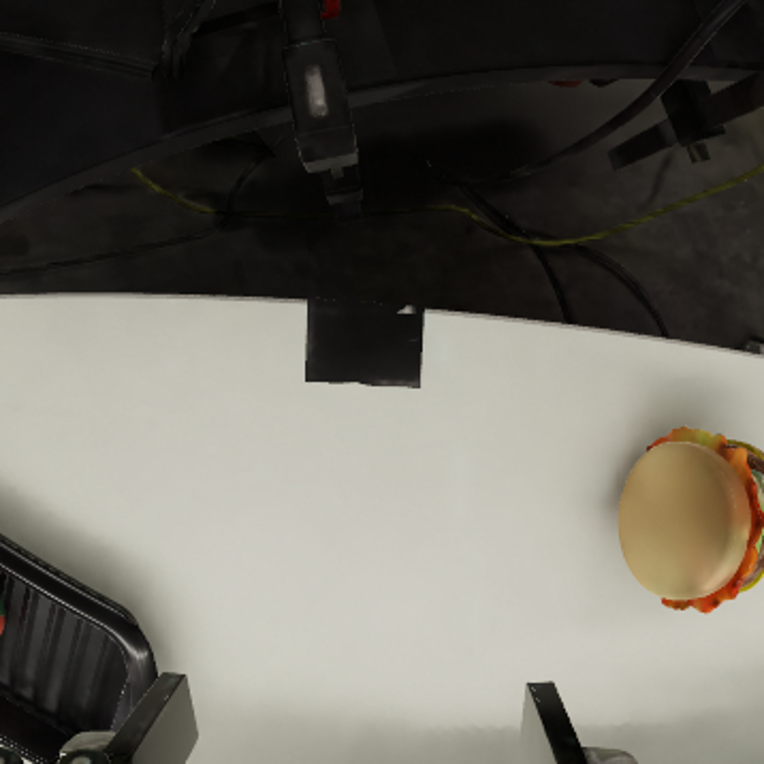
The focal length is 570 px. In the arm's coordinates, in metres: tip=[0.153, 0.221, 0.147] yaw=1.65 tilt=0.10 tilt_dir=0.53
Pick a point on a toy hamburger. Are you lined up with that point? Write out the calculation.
Toy hamburger: at (694, 528)
Where the gripper would land: (364, 525)
Error right in the picture ≈ 0.130 m
Error up in the picture ≈ 0.018 m
Picture right, in the arm's axes = (cos(yaw), sin(yaw)) = (cos(1.65), sin(1.65)) = (-0.079, 0.997)
Picture up, in the arm's axes = (-sin(yaw), cos(yaw)) = (-0.997, -0.079)
Move = error right × picture right + error up × picture up = 0.130 × (-0.079, 0.997) + 0.018 × (-0.997, -0.079) = (-0.028, 0.128) m
Target = tip + move = (0.153, 0.221) + (-0.028, 0.128) = (0.125, 0.349) m
Length of the move = √((-0.028)² + 0.128²) = 0.131 m
Lined up (within 0.02 m)? 0.131 ≥ 0.02, so no
